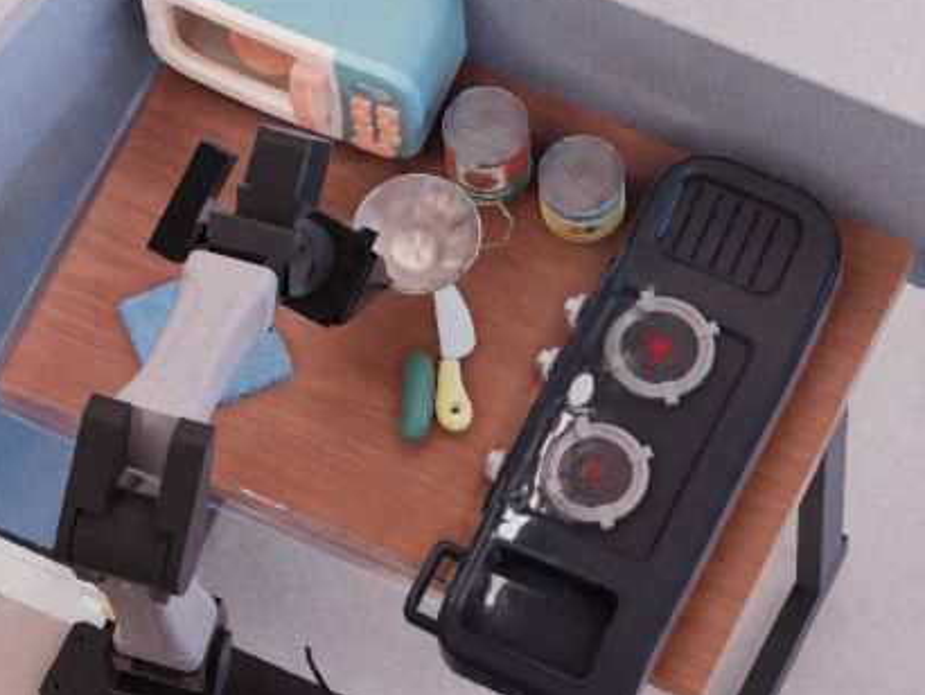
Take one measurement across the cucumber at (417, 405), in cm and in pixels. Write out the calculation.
Real size ≈ 7.1 cm
Opposite edges: (414, 442), (422, 352)
Apparent size = √((422 - 414)² + (442 - 352)²) = 90 px
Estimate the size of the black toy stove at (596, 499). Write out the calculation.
Real size ≈ 45.8 cm
Opposite edges: (502, 694), (756, 169)
Apparent size = √((756 - 502)² + (694 - 169)²) = 583 px
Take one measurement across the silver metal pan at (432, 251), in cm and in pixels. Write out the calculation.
Real size ≈ 9.2 cm
Opposite edges: (389, 180), (464, 273)
Apparent size = √((464 - 389)² + (273 - 180)²) = 119 px
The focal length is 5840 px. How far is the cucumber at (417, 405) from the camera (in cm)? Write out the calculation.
Distance = focal length · real size / apparent size = 5840 · 7.1 / 90 = 460.7 cm
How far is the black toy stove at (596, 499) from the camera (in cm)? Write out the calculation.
Distance = focal length · real size / apparent size = 5840 · 45.8 / 583 = 458.8 cm
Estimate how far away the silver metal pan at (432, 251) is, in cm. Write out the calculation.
Distance = focal length · real size / apparent size = 5840 · 9.2 / 119 = 451.5 cm
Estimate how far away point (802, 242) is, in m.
4.43
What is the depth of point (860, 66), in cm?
531.9
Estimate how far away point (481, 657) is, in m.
4.31
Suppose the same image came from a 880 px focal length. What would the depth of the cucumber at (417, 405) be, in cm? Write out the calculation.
Distance = focal length · real size / apparent size = 880 · 7.1 / 90 = 69.4 cm
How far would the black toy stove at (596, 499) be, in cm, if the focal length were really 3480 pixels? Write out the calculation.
Distance = focal length · real size / apparent size = 3480 · 45.8 / 583 = 273.4 cm
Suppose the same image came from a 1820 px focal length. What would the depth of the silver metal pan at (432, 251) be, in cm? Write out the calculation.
Distance = focal length · real size / apparent size = 1820 · 9.2 / 119 = 140.7 cm
